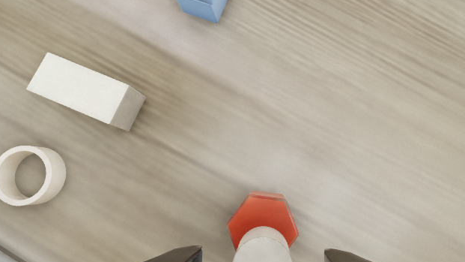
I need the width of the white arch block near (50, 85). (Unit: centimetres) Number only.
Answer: 2.8
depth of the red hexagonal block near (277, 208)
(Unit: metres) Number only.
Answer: 0.167
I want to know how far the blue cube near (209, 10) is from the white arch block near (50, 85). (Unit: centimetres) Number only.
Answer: 11.6
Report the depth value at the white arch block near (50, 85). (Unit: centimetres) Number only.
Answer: 19.0
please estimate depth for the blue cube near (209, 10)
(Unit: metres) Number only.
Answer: 0.207
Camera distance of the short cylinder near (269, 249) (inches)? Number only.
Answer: 5.3
